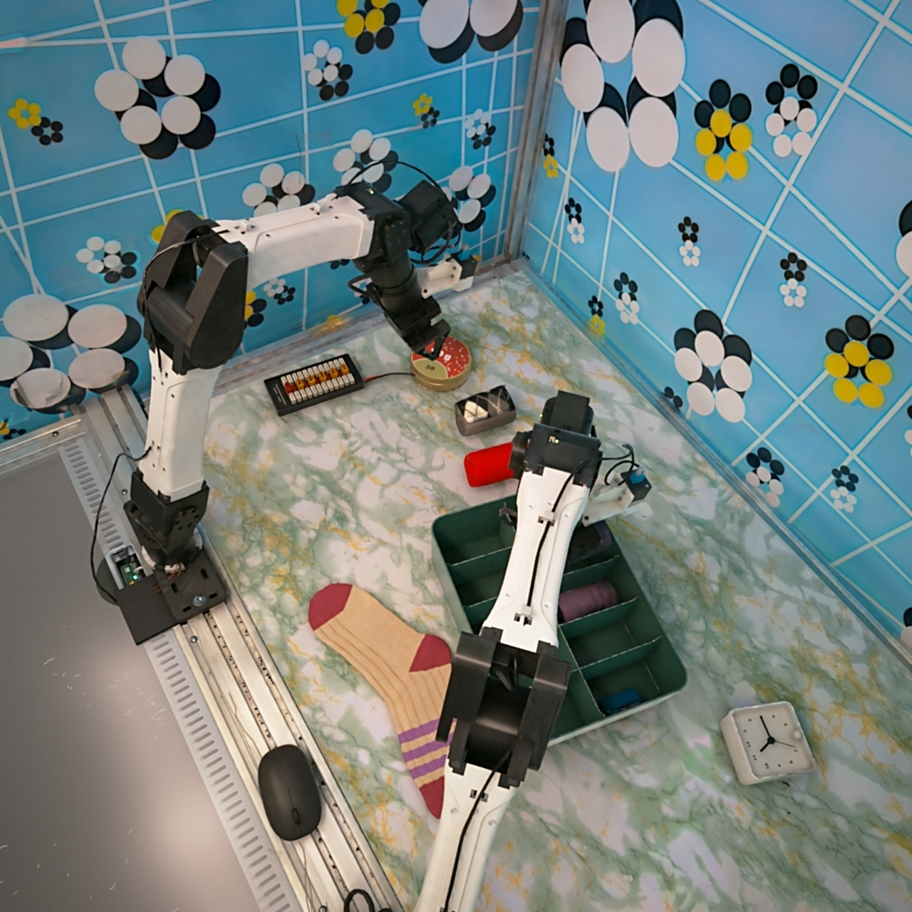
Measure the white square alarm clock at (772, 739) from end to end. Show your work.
True size ≈ 8.9 cm
Endpoints: (730, 754), (802, 730)
Apparent size = sqrt((802 - 730)^2 + (754 - 730)^2) = 76 px
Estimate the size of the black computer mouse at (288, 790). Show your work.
True size ≈ 10.1 cm
Endpoints: (276, 746), (302, 837)
Apparent size = sqrt((302 - 276)^2 + (837 - 746)^2) = 95 px
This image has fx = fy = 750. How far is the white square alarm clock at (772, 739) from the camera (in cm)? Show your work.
Distance = focal length * true size / apparent size = 750 * 8.9 / 76 = 87.8 cm
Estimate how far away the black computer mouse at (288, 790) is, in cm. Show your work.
Distance = focal length * true size / apparent size = 750 * 10.1 / 95 = 79.7 cm
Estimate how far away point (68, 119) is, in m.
0.838
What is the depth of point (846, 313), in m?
0.906
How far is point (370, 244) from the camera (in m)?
0.850
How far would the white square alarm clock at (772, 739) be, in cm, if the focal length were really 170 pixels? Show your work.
Distance = focal length * true size / apparent size = 170 * 8.9 / 76 = 19.9 cm
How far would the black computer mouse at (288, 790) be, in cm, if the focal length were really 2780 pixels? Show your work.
Distance = focal length * true size / apparent size = 2780 * 10.1 / 95 = 295.6 cm
